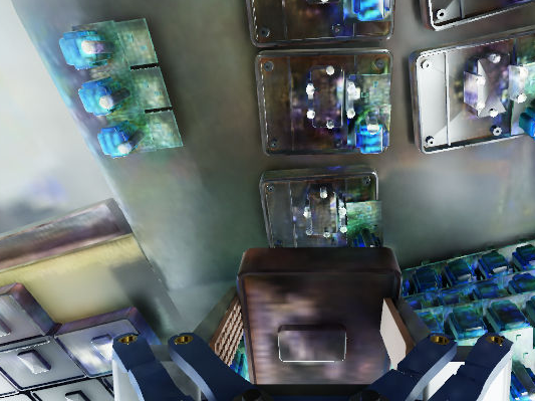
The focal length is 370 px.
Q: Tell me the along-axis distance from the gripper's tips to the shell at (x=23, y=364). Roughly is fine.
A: About 21 cm
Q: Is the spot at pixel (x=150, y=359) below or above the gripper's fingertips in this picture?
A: Below
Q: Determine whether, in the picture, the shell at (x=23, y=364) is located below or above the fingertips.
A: Below
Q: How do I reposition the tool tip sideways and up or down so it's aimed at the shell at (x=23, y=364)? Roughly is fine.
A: 33 cm left, 16 cm down
